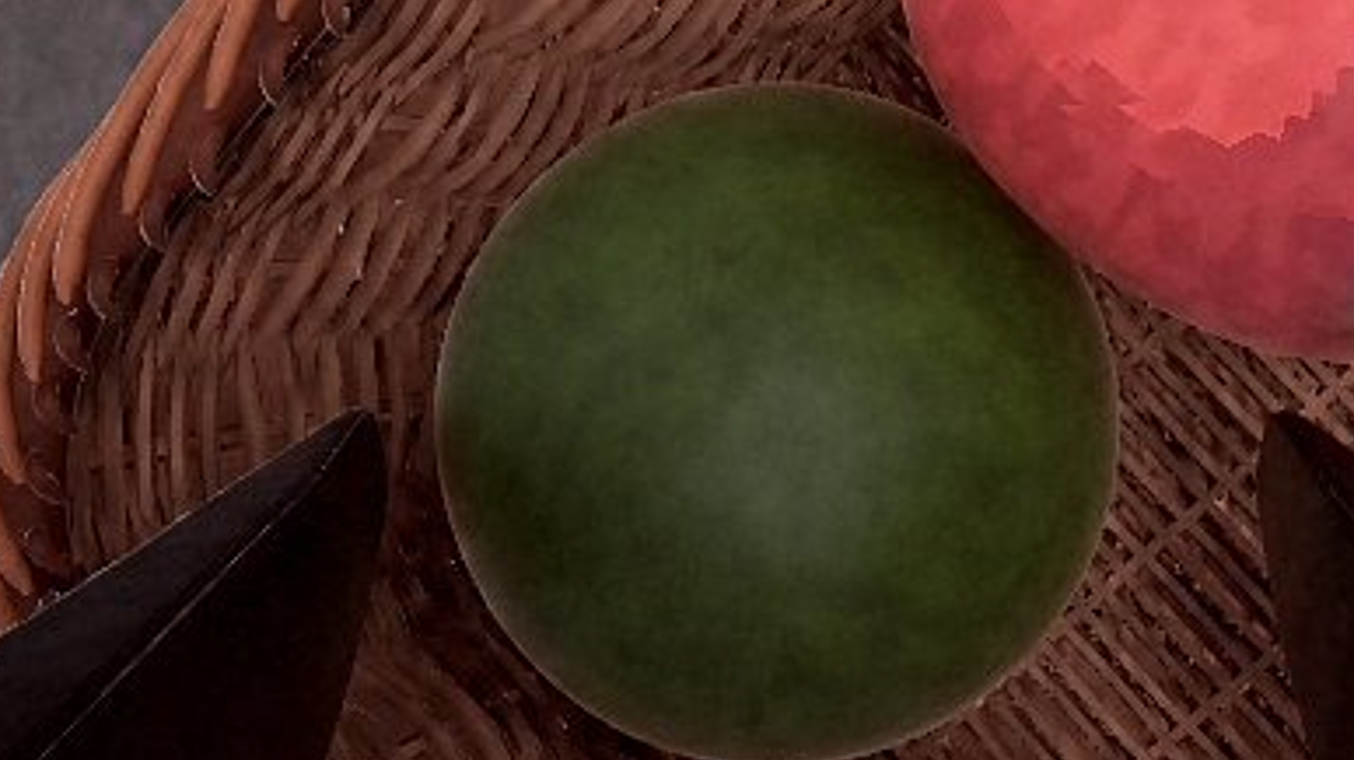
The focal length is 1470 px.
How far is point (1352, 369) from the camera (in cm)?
15.8
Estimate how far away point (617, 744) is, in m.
0.167
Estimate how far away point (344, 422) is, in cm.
12.4
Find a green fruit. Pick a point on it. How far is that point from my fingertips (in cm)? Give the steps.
Where the fingertips would meet: at (820, 461), depth ≈ 13.3 cm
Green fruit: at (897, 478), depth ≈ 11.6 cm
Ahead = object depth − fingertip depth = 11.6 − 13.3 = -1.7 cm
Right of the fingertips ≈ 0.6 cm
Down from the fingertips ≈ 0.0 cm
Distance = √(ahead² + right² + down²) = √((-1.7)² + 0.6² + 0.0²) = 1.8 cm
